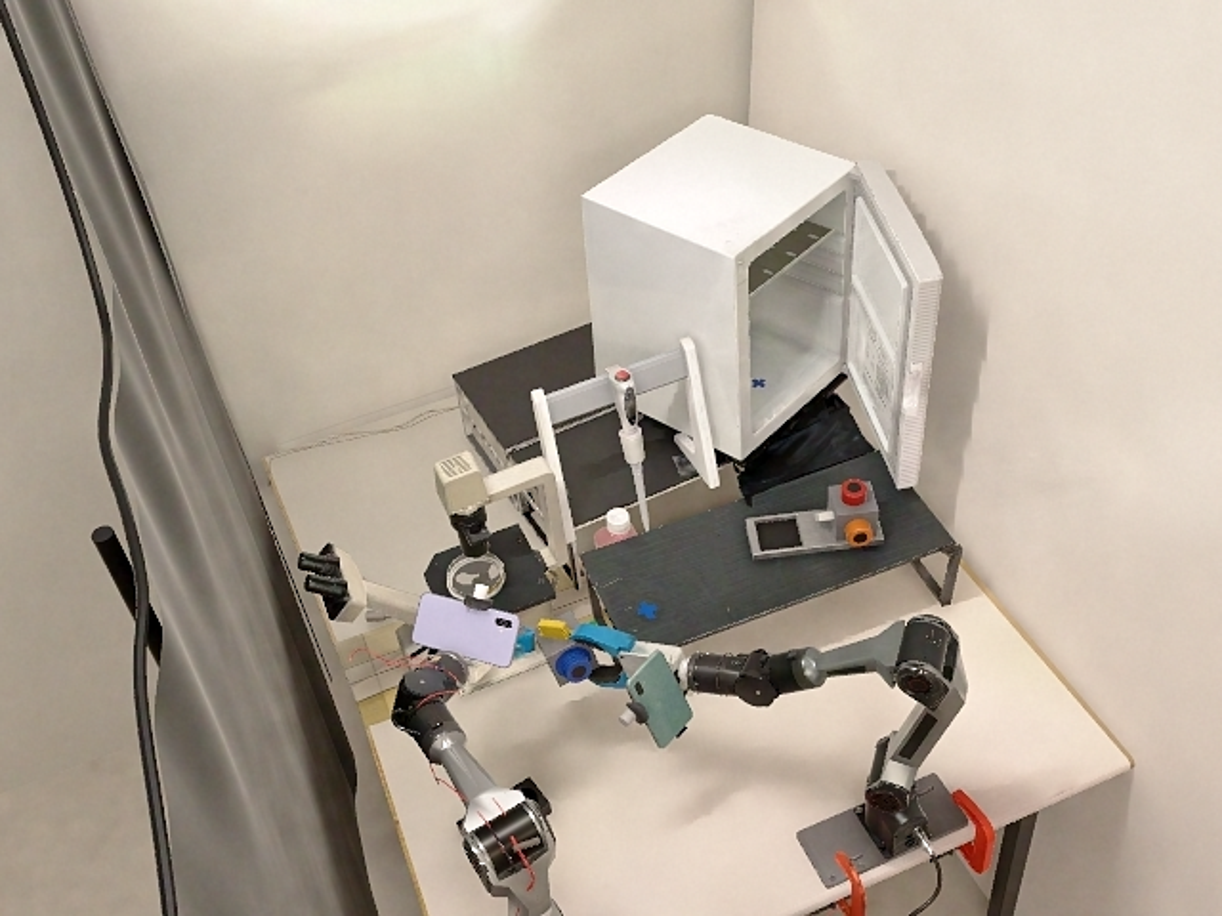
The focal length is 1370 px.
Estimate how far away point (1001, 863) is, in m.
2.501
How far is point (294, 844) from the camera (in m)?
1.815
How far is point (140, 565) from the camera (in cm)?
129.2
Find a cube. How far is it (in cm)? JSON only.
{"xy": [550, 647], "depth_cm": 207.1}
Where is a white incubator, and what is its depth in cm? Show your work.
Pixel: (715, 214)
Edge pixels: (733, 462), (776, 135)
Span in the image = sqrt((776 - 733)^2 + (462 - 135)^2) = 330 px
Physical span: about 56.7 cm
Depth = focal length * physical span / span in the image = 1370 * 56.7 / 330 = 235.4 cm
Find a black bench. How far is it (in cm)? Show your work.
Pixel: (684, 598)
Edge pixels: (586, 578), (944, 523)
Span in the image = sqrt((944 - 586)^2 + (578 - 523)^2) = 362 px
Physical span: about 61.1 cm
Depth = focal length * physical span / span in the image = 1370 * 61.1 / 362 = 231.2 cm
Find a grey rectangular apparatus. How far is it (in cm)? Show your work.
Pixel: (842, 525)
Edge pixels: (748, 535), (878, 509)
Span in the image = sqrt((878 - 748)^2 + (535 - 509)^2) = 133 px
Physical span: about 22.0 cm
Depth = focal length * physical span / span in the image = 1370 * 22.0 / 133 = 226.6 cm
